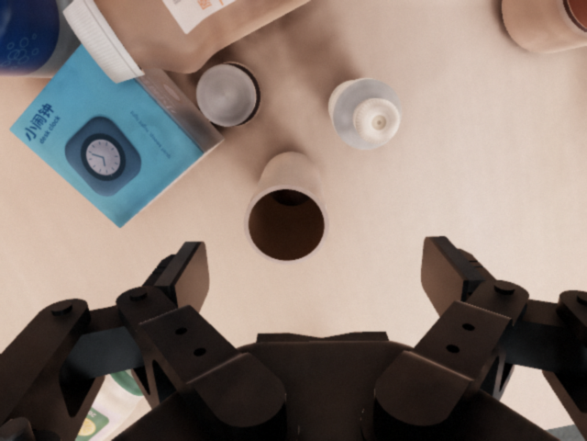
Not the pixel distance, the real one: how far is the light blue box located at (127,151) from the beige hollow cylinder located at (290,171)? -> 9.5 centimeters
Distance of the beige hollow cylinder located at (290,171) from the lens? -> 22.1 centimeters
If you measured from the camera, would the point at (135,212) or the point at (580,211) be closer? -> The point at (135,212)
